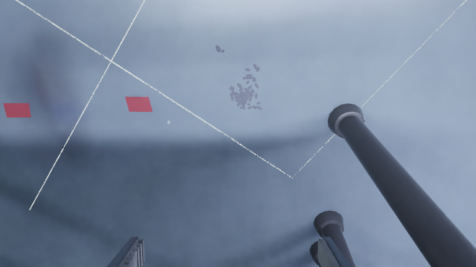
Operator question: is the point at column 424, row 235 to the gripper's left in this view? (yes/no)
No

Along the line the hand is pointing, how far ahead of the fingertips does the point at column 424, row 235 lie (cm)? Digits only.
18.3

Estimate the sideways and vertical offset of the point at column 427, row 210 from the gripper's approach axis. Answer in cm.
right: 23.4; down: 6.0

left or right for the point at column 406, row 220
right

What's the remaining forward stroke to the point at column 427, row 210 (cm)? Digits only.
20.7

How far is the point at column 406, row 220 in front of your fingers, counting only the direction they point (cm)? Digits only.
21.8

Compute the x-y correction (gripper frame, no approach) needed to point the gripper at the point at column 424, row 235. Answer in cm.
right: 21.7; down: 8.1

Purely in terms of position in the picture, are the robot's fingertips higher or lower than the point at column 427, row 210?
Lower

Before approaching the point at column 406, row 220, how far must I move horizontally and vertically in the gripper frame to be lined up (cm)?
right: 21.6; down: 7.8

